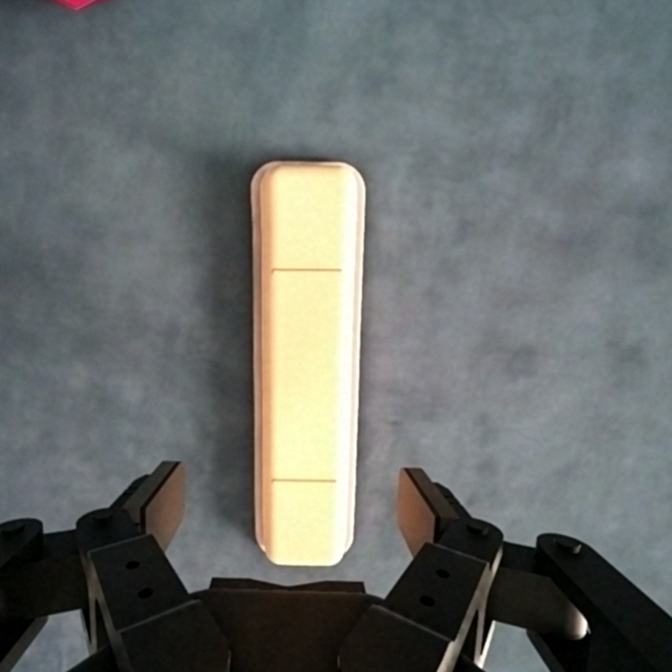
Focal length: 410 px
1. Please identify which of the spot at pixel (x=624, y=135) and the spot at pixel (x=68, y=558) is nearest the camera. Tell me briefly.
The spot at pixel (x=68, y=558) sits closer.
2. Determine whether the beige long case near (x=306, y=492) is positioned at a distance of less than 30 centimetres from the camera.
yes
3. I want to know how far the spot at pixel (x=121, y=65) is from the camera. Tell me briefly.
About 19.2 centimetres.
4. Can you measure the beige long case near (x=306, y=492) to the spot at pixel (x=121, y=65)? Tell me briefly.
22.0 centimetres
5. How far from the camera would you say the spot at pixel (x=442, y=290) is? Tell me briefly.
About 21.3 centimetres.
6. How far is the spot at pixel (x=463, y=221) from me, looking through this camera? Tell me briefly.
Around 21.1 centimetres.
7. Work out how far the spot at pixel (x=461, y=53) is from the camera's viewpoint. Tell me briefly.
Roughly 20.4 centimetres from the viewpoint.
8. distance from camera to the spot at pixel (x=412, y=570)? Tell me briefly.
The depth is 7.6 centimetres.
